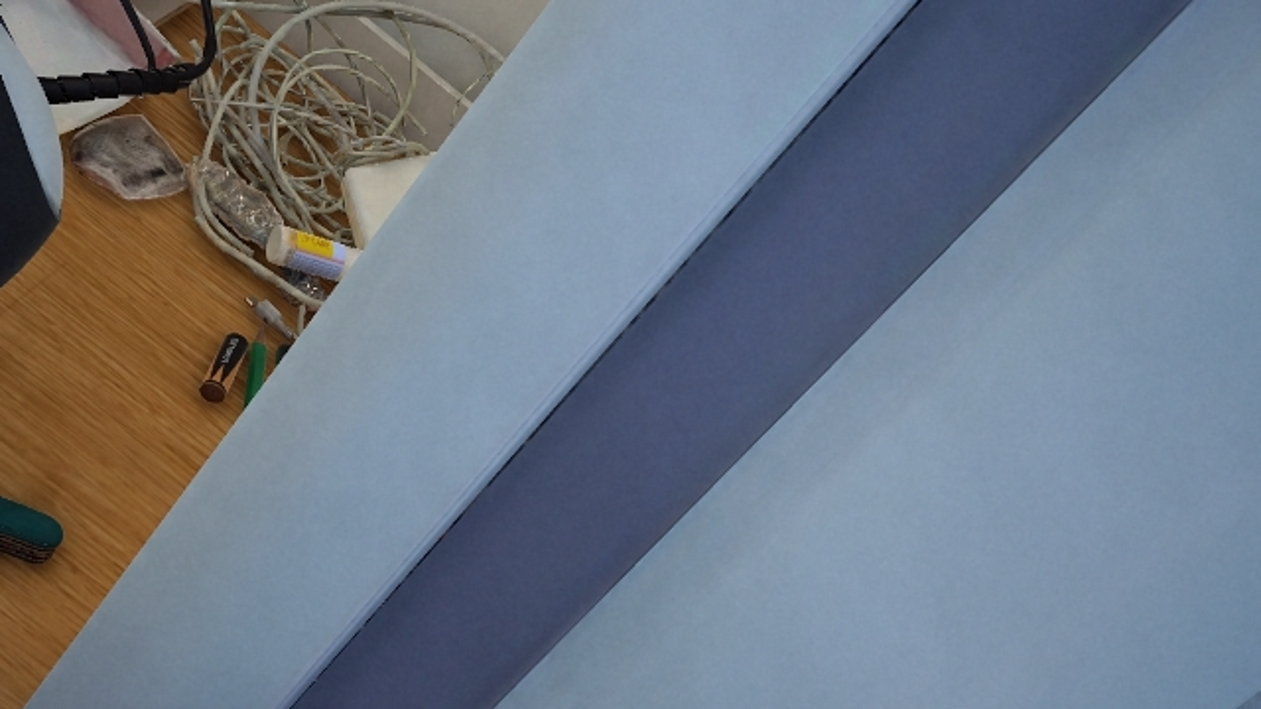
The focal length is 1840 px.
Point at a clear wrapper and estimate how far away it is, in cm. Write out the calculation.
Pixel: (255, 227)
Edge pixels: (192, 161), (271, 232)
Apparent span = sqrt((271 - 192)^2 + (232 - 161)^2) = 106 px
Physical span ≈ 6.4 cm
Depth = focal length * physical span / apparent span = 1840 * 6.4 / 106 = 111.1 cm
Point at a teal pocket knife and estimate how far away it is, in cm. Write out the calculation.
Pixel: (34, 540)
Edge pixels: (16, 557), (35, 510)
Apparent span = sqrt((35 - 16)^2 + (557 - 510)^2) = 51 px
Physical span ≈ 2.3 cm
Depth = focal length * physical span / apparent span = 1840 * 2.3 / 51 = 83.0 cm
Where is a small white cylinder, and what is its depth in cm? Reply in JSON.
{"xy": [304, 258], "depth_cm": 108.3}
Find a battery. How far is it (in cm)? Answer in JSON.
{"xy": [221, 375], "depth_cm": 99.5}
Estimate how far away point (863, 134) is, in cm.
43.2
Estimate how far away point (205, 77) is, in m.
1.126
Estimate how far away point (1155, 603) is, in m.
0.405
